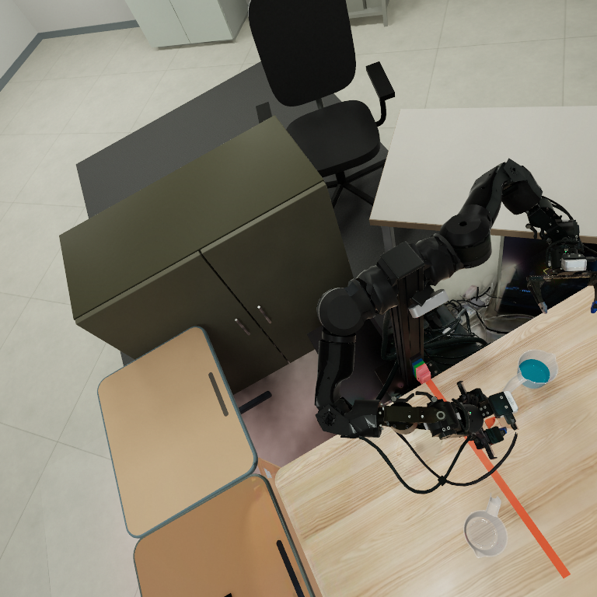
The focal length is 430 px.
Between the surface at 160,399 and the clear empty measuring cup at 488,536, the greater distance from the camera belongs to the surface at 160,399.
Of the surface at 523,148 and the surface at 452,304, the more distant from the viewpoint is the surface at 452,304.
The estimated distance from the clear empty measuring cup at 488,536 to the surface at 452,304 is 4.1 feet.
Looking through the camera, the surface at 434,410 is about 2.7 feet away.
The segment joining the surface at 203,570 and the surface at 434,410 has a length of 2.7 feet.
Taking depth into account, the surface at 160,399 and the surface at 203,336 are 0.8 feet apart.
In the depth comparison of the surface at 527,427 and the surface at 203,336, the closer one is the surface at 527,427.
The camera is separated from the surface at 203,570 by 3.8 feet.
